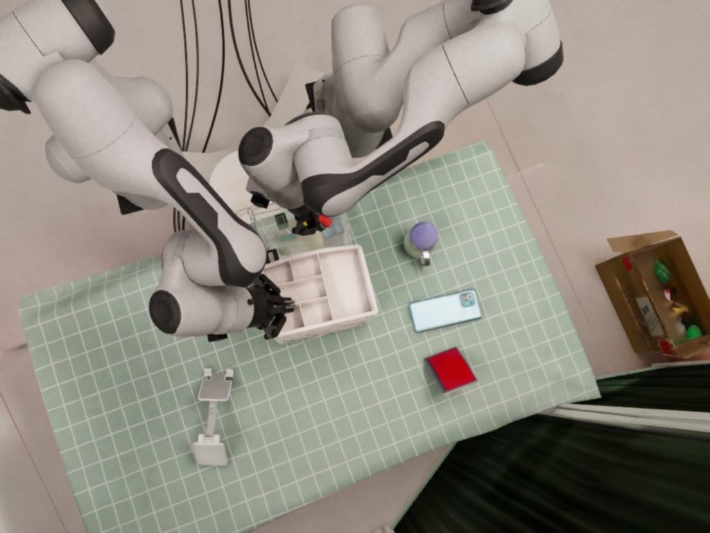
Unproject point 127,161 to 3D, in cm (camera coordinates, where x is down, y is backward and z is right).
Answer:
(-14.8, -97.1, -32.0)

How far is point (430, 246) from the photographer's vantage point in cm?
155.1

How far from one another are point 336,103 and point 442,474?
48.28 inches

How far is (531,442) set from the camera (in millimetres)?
1615

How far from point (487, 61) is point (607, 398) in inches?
34.38

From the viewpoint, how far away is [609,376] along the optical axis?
7.506ft

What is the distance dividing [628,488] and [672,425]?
0.392ft

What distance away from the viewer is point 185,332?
1.100 m

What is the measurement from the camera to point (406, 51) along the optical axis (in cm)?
125.5

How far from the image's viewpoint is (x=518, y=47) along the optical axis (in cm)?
106.2

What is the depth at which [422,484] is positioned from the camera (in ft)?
7.286

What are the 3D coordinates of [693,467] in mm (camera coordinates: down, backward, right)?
(278, -955, 470)

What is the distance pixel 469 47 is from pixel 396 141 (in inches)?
7.05

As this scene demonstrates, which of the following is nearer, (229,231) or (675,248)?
(229,231)

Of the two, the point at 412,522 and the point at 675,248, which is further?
the point at 675,248

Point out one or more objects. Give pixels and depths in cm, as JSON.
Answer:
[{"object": "smartphone", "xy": [430, 314], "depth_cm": 161.4}, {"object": "open carton", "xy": [656, 314], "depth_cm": 214.0}, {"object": "purple ball", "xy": [425, 241], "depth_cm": 153.8}, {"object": "red box", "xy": [462, 390], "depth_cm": 151.9}]

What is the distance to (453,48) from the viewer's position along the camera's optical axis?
1.070 m

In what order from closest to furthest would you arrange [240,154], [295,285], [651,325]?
[240,154]
[295,285]
[651,325]
